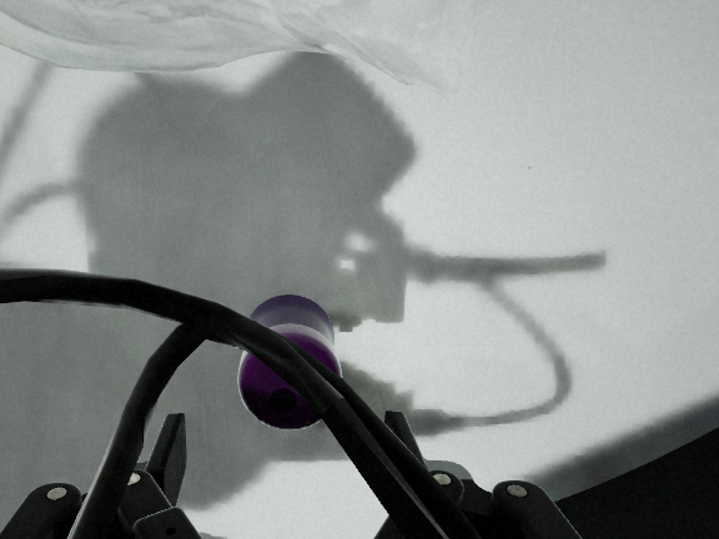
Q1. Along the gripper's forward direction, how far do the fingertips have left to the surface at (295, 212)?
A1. 8.4 cm

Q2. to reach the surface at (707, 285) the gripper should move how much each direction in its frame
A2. 21.2 cm to the right, 3.0 cm up, 8.3 cm forward

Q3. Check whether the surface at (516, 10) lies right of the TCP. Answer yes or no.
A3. yes

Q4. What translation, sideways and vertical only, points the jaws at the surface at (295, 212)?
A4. 0.6 cm to the right, 6.7 cm up

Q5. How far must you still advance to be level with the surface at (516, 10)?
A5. 8.3 cm

